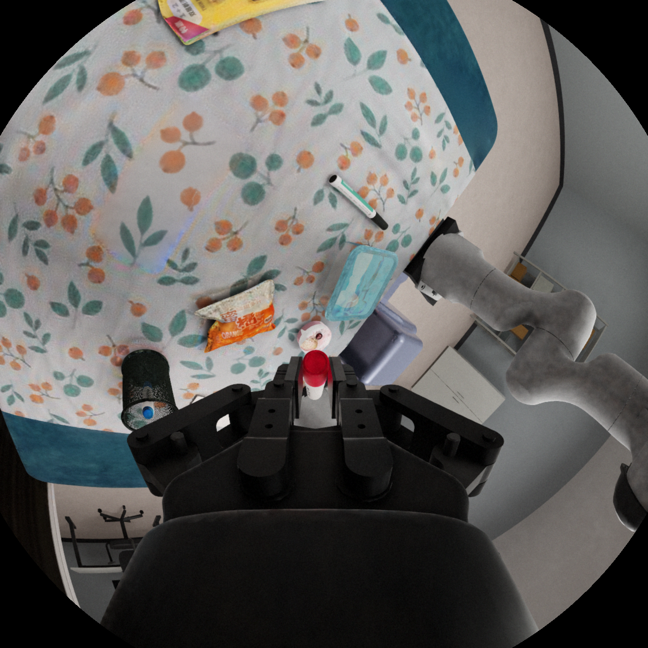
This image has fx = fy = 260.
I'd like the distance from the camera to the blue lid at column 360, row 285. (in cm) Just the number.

42.8

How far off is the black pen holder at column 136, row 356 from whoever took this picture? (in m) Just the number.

0.311

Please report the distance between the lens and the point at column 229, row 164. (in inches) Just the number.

9.6

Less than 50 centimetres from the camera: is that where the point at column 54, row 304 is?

yes

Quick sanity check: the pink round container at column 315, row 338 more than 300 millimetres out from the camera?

yes

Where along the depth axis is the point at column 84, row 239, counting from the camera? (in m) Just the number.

0.192

